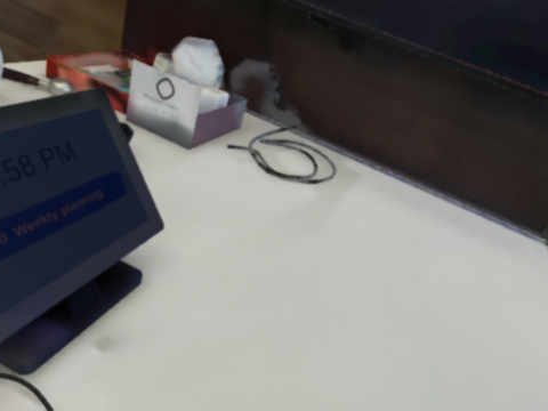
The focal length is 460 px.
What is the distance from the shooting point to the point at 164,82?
2.850ft

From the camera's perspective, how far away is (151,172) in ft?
2.577

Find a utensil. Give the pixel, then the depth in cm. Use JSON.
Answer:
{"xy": [63, 85], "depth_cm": 93.6}

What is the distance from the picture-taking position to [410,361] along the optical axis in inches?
22.00

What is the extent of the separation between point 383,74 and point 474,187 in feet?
1.088

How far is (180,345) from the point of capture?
0.488 m

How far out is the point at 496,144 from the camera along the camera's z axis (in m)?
0.978

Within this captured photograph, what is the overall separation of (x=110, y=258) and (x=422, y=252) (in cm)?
54.0

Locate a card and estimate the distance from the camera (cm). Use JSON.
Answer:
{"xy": [159, 109], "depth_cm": 89.5}

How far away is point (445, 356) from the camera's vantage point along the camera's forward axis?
1.915ft

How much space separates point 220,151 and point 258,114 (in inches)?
11.07

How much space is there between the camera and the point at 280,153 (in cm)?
101.9

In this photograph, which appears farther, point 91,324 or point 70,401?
point 91,324

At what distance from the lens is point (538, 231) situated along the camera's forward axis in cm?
100.2

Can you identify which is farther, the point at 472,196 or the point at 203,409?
the point at 472,196

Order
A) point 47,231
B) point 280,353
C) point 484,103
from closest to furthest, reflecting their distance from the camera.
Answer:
1. point 47,231
2. point 280,353
3. point 484,103

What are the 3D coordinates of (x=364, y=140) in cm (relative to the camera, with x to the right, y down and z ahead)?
(21.9, -15.5, 109.8)

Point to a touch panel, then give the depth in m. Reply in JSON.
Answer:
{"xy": [82, 188], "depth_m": 0.476}

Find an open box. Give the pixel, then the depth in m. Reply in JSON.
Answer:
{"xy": [220, 123], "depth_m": 0.979}

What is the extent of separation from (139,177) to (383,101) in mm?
676

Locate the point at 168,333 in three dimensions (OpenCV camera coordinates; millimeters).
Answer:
(-112, 137, 497)
